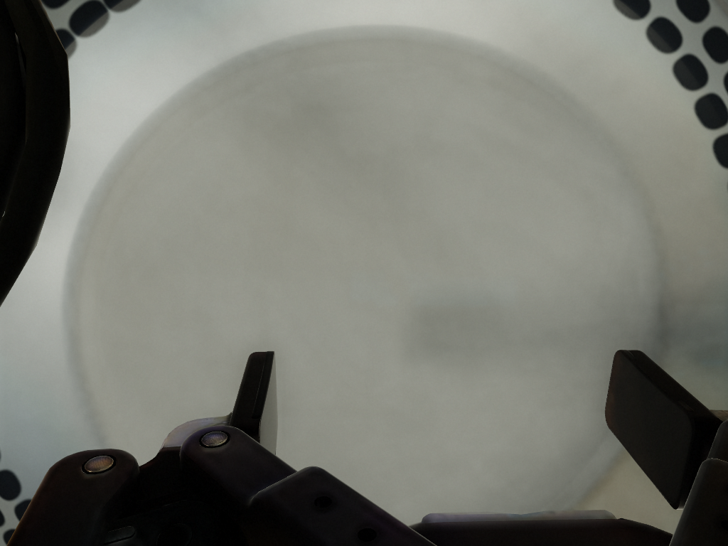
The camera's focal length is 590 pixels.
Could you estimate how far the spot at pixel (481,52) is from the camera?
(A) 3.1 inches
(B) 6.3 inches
B

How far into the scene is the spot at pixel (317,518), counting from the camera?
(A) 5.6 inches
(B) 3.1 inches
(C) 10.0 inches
B

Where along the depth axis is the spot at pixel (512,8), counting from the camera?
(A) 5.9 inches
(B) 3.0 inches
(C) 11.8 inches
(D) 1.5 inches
A

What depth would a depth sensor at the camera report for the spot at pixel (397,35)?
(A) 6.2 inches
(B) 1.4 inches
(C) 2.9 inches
A

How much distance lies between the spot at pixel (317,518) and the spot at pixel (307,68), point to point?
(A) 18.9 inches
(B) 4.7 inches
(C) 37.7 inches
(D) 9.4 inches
B

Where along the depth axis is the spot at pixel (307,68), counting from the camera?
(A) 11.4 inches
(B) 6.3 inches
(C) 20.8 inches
B

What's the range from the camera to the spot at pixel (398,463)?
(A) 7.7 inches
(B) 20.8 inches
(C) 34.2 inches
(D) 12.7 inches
A

